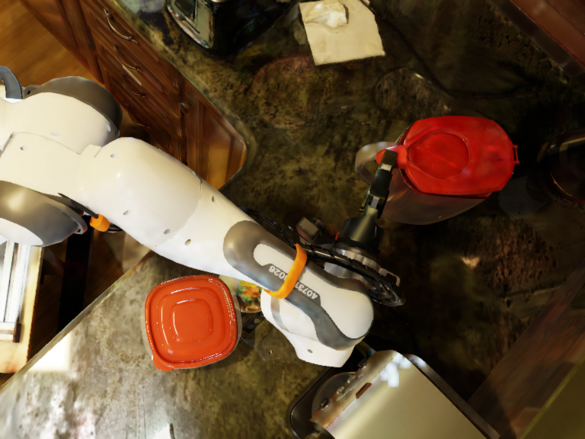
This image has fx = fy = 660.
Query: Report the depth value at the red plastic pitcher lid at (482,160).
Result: 107.4 cm
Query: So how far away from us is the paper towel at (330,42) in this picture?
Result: 142.1 cm
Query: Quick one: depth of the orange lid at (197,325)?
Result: 115.9 cm
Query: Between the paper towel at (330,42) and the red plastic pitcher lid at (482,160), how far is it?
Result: 50.4 cm
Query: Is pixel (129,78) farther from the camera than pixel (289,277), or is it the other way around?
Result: pixel (129,78)
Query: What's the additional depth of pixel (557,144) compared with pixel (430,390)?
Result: 46.9 cm
